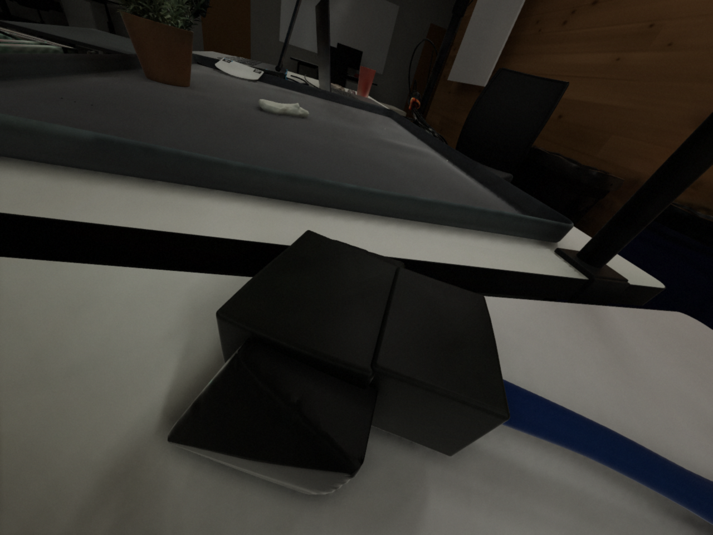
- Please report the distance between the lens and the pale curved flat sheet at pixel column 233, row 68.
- 724 millimeters
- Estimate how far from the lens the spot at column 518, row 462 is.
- 103 millimeters
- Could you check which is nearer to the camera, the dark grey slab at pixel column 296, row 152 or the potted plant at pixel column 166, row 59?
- The dark grey slab
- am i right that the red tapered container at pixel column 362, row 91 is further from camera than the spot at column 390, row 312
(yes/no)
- Yes
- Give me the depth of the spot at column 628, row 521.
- 96 millimeters
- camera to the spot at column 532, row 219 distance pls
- 263 millimeters
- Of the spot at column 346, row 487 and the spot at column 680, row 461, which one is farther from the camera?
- The spot at column 680, row 461
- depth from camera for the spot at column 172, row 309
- 118 millimeters
